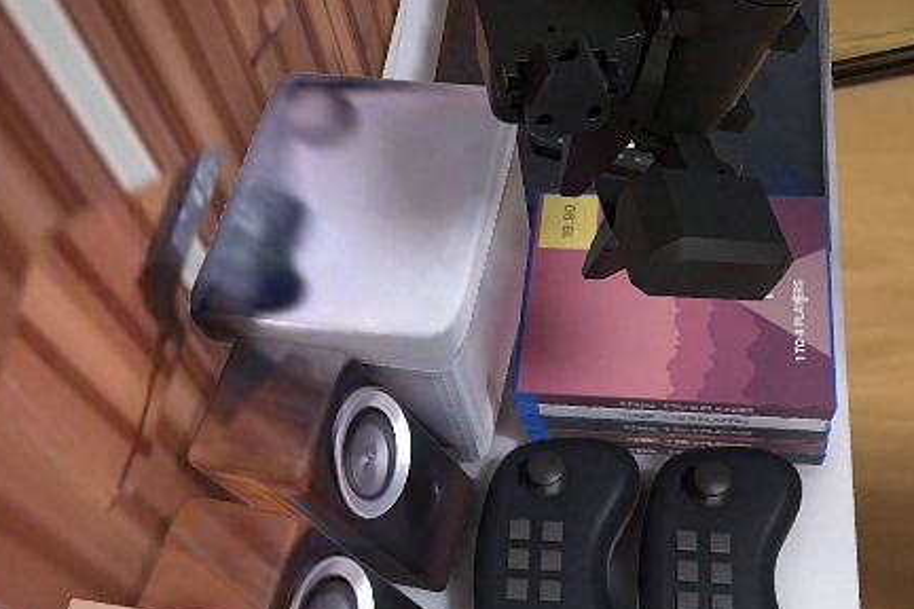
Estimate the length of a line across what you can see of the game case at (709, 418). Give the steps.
Actual span: about 16.7 cm
Opposite edges: (514, 408), (829, 425)
Span in the image = sqrt((829 - 514)^2 + (425 - 408)^2) = 315 px
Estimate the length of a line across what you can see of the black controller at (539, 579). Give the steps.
Actual span: about 7.0 cm
Opposite edges: (472, 581), (606, 579)
Span in the image = sqrt((606 - 472)^2 + (581 - 579)^2) = 134 px
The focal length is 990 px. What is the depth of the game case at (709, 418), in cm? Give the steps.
Distance from the camera = focal length * actual span / span in the image = 990 * 16.7 / 315 = 52.5 cm
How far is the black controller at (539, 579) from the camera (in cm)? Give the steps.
Distance from the camera = focal length * actual span / span in the image = 990 * 7.0 / 134 = 51.7 cm
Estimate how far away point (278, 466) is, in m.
0.443
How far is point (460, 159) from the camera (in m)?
0.496
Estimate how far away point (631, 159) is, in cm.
60.8
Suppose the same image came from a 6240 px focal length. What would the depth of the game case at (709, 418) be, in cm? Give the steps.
Distance from the camera = focal length * actual span / span in the image = 6240 * 16.7 / 315 = 330.8 cm
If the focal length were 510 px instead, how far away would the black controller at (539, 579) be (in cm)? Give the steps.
Distance from the camera = focal length * actual span / span in the image = 510 * 7.0 / 134 = 26.6 cm
